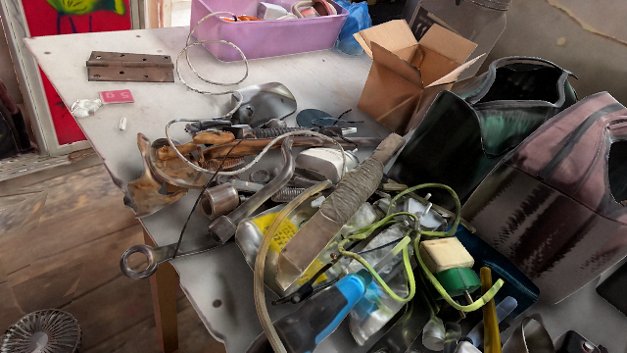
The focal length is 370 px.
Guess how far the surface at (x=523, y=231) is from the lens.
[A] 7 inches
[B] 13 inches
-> [B] 13 inches
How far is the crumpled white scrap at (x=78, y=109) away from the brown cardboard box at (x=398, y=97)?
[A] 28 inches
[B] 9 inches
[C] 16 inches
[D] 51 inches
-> [C] 16 inches
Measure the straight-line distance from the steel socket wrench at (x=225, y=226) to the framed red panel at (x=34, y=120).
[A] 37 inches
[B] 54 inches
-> [B] 54 inches
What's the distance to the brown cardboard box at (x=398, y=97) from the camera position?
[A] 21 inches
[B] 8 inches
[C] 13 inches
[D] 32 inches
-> [A] 21 inches
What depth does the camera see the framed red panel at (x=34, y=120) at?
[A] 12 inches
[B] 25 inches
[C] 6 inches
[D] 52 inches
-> [D] 52 inches
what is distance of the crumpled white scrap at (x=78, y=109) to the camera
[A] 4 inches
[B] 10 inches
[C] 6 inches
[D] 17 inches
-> [D] 17 inches
